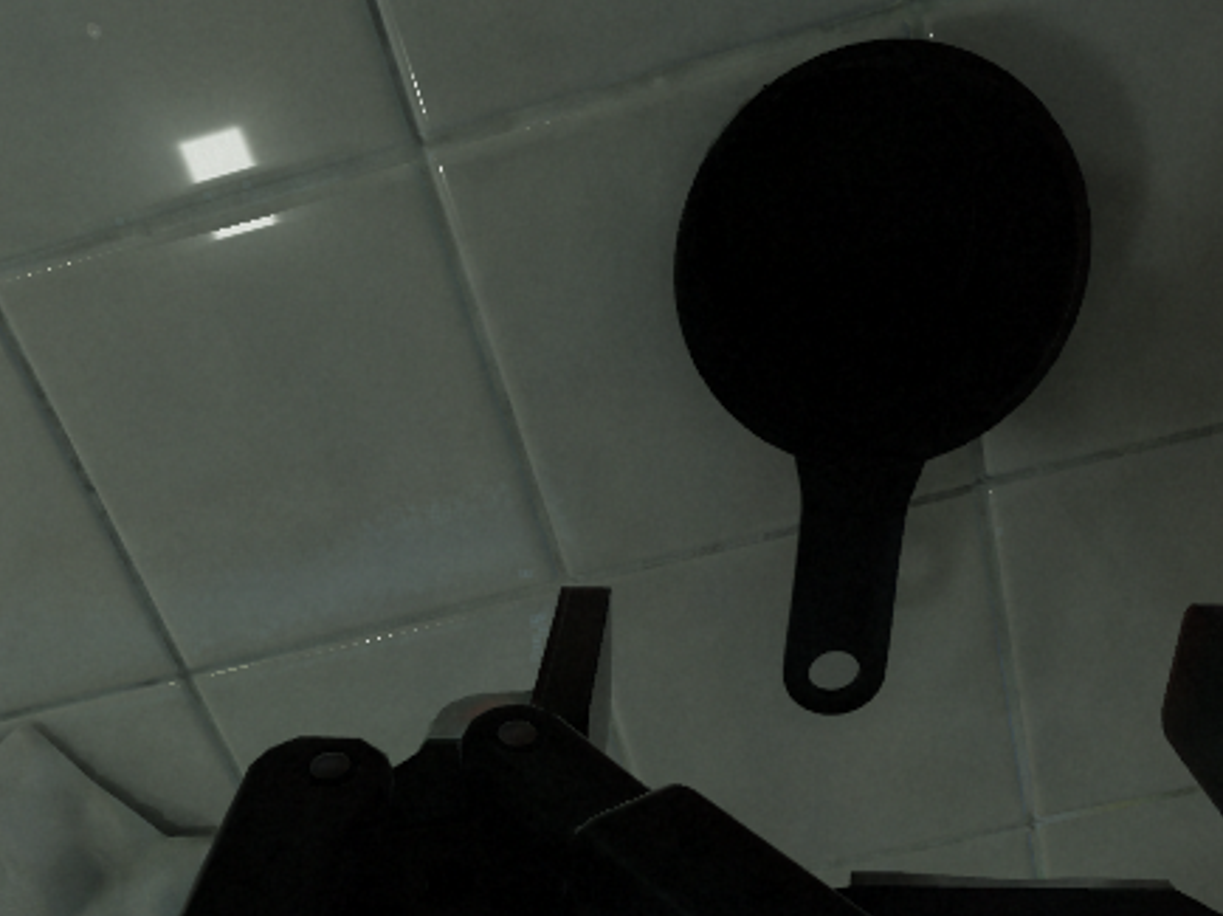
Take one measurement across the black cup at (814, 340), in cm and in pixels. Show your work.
Physical size ≈ 6.9 cm
Edge pixels: (673, 264), (985, 432)
Apparent size = √((985 − 673)² + (432 − 264)²) = 354 px
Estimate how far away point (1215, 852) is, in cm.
34.2
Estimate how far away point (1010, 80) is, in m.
0.192
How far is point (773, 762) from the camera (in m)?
0.327
